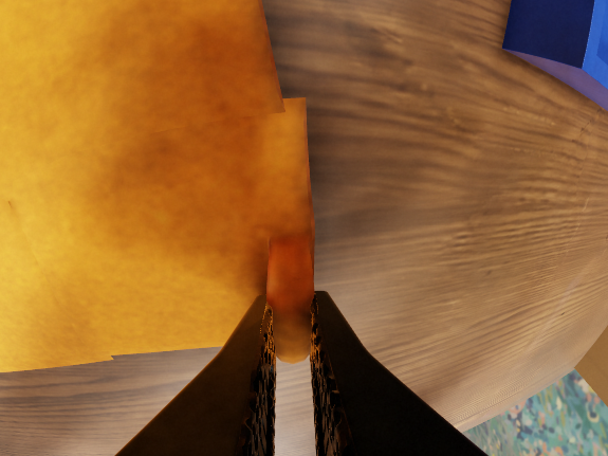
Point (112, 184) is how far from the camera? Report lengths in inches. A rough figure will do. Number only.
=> 3
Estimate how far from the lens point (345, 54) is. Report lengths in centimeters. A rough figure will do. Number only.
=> 10
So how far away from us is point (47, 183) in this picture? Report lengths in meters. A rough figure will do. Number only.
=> 0.07
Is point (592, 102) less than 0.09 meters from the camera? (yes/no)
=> No.
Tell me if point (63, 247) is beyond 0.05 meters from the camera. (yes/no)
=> Yes.
